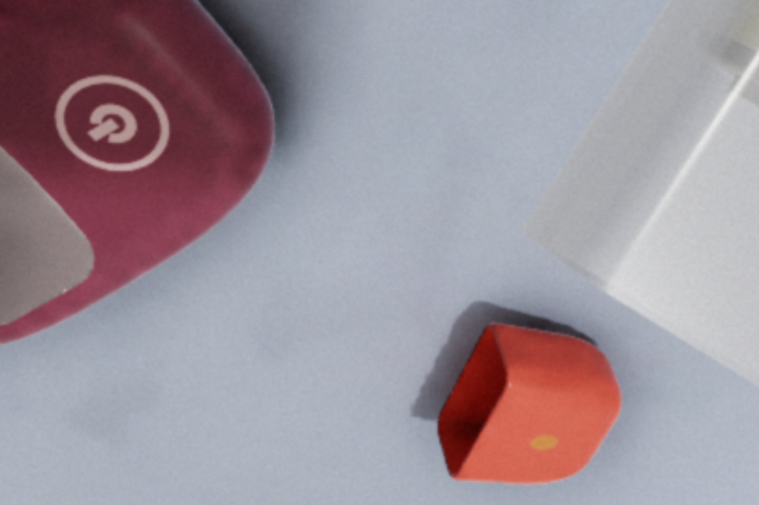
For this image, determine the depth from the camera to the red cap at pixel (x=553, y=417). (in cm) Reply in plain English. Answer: The z-distance from the camera to the red cap at pixel (x=553, y=417) is 28.3 centimeters.
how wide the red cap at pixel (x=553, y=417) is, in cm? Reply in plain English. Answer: Edge to edge, the red cap at pixel (x=553, y=417) spans 3.0 centimeters.
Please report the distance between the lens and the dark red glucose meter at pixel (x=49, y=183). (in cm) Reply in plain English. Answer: The distance between the lens and the dark red glucose meter at pixel (x=49, y=183) is 25.5 centimeters.
